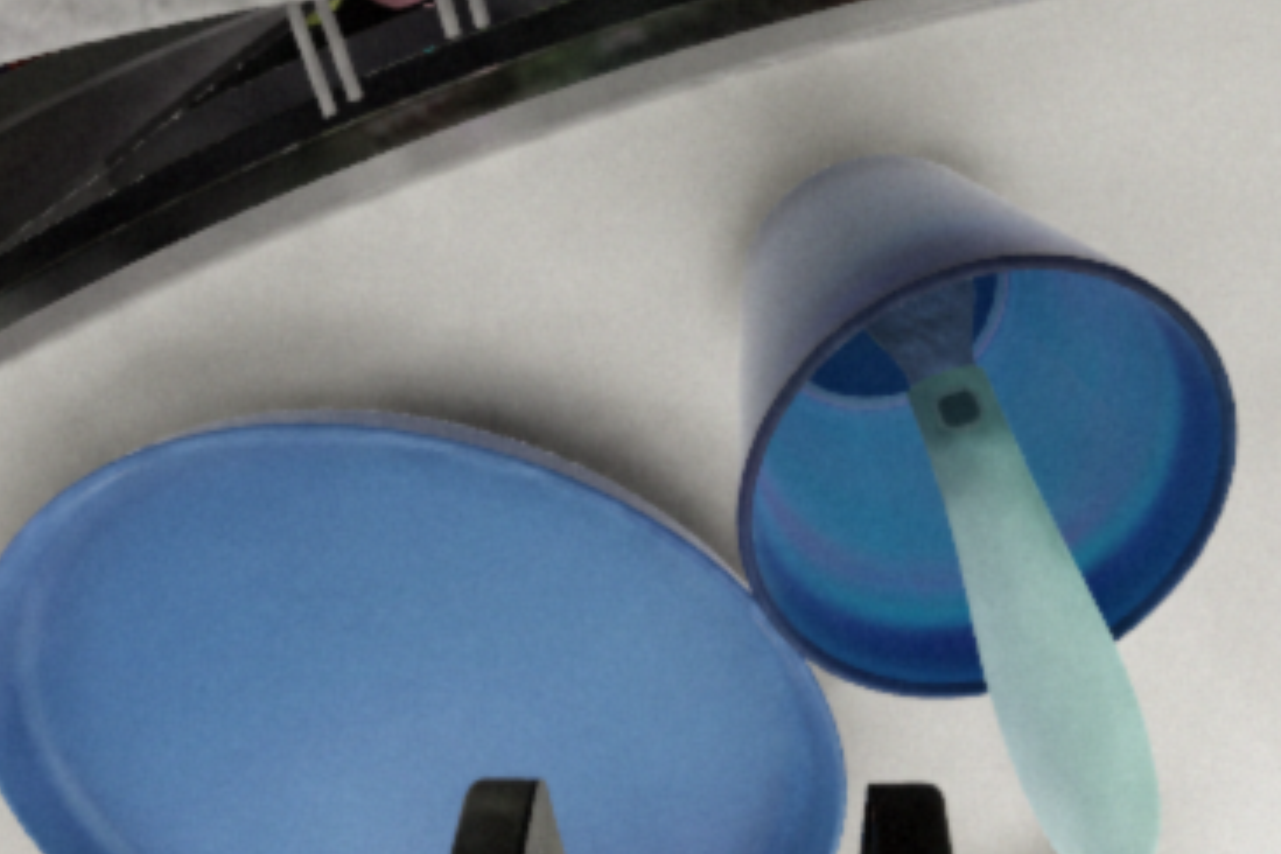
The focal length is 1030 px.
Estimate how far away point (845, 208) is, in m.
0.165
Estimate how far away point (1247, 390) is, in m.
0.240
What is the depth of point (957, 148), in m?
0.199
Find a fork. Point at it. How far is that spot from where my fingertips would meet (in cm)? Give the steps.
Where the fingertips would meet: pixel (705, 837), depth ≈ 9.6 cm
Fork: pixel (1016, 610), depth ≈ 15.8 cm
Forward = object depth - fingertip depth = 15.8 - 9.6 = 6.2 cm
Right of the fingertips ≈ 4.5 cm
Down from the fingertips ≈ -1.4 cm
Total distance = √(forward² + right² + down²) = √(6.2² + 4.5² + (-1.4)²) = 7.8 cm
